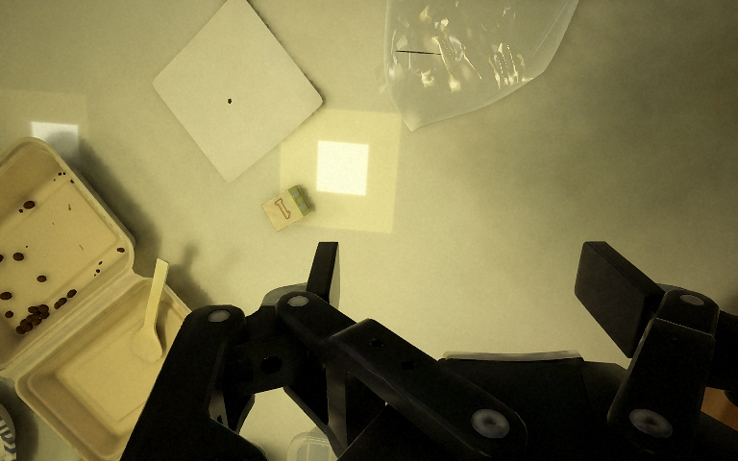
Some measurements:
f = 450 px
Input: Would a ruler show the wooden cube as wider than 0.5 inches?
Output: Yes.
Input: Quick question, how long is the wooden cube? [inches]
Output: 1.6
